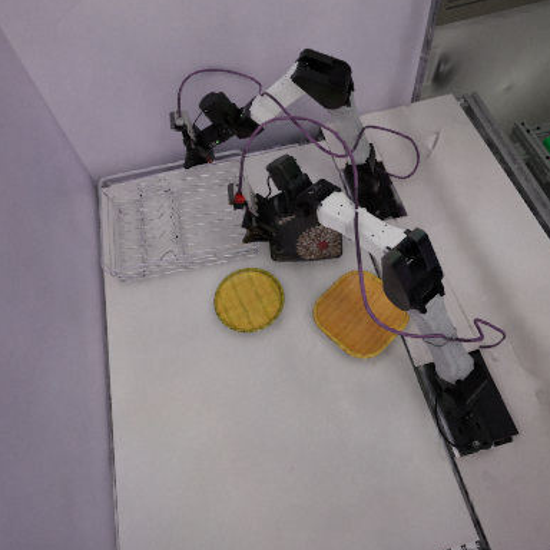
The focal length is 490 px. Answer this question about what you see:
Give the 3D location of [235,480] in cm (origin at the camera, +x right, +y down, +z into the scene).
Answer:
(-8.4, 44.0, 107.4)

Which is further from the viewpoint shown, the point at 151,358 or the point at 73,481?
the point at 151,358

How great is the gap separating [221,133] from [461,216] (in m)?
0.685

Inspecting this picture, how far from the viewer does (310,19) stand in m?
1.215

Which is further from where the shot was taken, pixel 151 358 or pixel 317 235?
pixel 317 235

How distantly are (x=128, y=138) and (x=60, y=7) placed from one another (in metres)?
0.409

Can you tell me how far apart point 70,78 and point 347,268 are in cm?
84.4

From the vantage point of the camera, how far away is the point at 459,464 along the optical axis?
41.14 inches

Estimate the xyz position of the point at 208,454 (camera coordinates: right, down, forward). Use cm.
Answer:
(-14.7, 39.6, 110.3)

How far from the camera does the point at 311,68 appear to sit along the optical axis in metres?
1.064

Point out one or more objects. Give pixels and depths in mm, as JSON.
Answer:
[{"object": "round plate", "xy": [247, 298], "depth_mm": 1268}]

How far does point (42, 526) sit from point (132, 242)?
2.539ft

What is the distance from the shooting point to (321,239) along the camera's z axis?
52.51 inches

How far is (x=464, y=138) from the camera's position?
1465 mm

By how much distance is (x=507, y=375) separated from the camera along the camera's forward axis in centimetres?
112.3

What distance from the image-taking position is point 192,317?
1.264 metres

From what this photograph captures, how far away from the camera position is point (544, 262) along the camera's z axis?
124.9cm

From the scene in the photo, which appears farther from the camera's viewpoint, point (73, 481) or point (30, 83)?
point (30, 83)
